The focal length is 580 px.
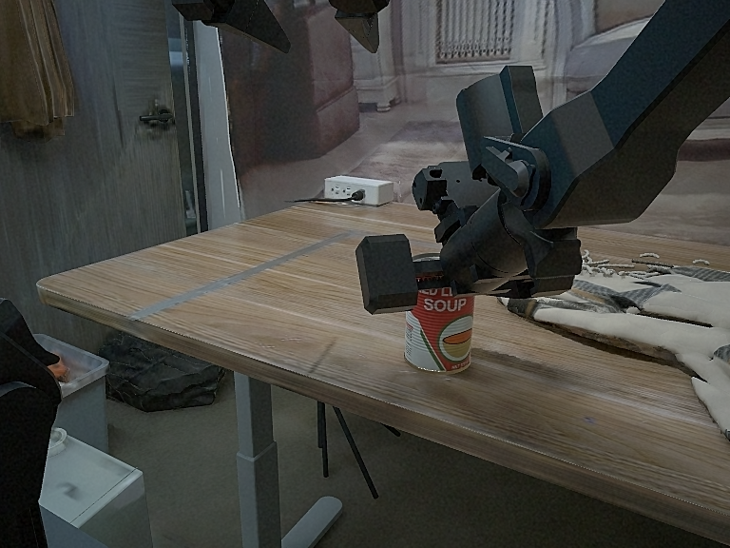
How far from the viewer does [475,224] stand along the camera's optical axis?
415 mm

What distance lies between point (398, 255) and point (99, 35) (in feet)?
6.704

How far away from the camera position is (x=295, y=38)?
130.8cm

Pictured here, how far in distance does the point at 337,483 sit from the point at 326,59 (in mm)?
1171

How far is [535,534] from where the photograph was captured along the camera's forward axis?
5.035 feet

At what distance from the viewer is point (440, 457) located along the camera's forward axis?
1.838 m

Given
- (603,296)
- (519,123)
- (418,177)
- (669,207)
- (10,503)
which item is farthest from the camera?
(669,207)

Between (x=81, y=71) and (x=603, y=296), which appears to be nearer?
(x=603, y=296)

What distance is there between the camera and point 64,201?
6.775ft

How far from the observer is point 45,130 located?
1876 millimetres

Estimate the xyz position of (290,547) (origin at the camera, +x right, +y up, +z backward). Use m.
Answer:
(-0.184, -0.674, -1.437)

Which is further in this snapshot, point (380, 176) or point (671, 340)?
point (380, 176)

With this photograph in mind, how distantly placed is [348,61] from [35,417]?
1.109m

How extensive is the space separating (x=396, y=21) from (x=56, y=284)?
774mm

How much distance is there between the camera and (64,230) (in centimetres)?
208.5

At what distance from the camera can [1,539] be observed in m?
0.279

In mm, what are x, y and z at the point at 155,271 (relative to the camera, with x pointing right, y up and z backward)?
(-299, 3, -832)
